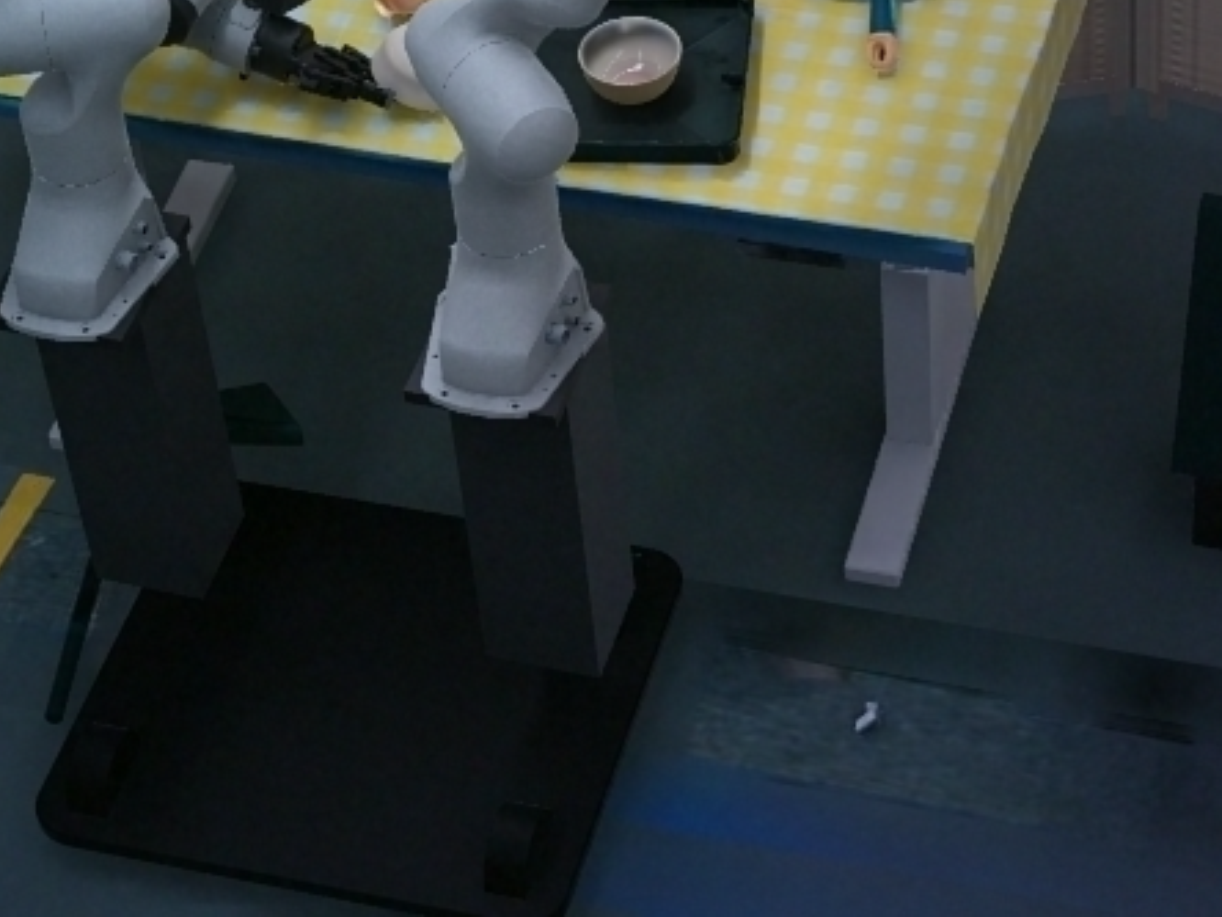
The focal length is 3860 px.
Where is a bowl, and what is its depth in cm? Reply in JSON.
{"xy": [628, 42], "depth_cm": 446.8}
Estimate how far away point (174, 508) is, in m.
4.530
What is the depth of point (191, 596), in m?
4.642
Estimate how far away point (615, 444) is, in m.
4.384
